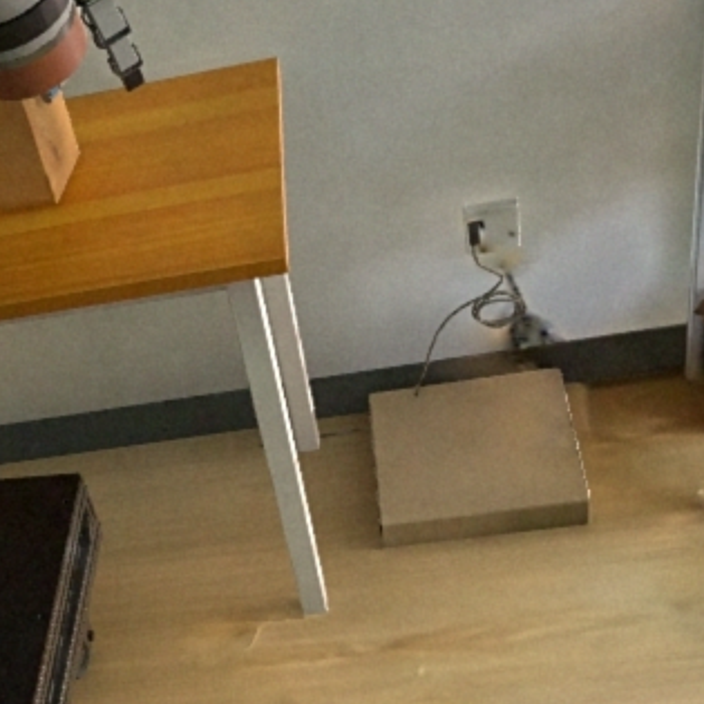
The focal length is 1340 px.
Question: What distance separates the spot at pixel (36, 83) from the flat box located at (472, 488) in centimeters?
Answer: 122

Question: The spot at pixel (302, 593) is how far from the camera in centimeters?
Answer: 218

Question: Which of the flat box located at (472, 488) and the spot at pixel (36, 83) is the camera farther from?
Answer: flat box located at (472, 488)

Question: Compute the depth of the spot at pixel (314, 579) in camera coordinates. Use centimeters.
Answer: 215

